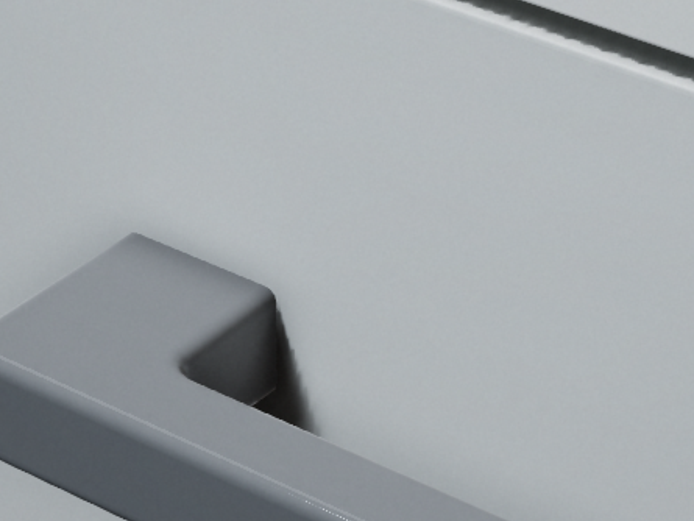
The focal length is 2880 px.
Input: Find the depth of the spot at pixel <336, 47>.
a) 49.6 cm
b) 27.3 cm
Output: b)
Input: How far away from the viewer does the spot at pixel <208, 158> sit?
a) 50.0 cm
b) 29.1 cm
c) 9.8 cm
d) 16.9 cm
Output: b)
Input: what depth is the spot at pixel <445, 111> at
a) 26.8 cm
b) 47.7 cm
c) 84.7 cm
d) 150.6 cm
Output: a)
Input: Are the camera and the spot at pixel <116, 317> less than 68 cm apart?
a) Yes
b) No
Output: a)
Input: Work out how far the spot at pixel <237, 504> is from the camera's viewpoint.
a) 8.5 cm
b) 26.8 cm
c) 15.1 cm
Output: b)
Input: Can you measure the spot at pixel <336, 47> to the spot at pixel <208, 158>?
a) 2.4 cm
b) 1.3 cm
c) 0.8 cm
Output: a)
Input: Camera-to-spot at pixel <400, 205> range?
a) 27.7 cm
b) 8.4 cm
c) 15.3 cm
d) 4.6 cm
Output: a)
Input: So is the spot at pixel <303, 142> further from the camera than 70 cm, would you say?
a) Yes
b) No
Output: b)
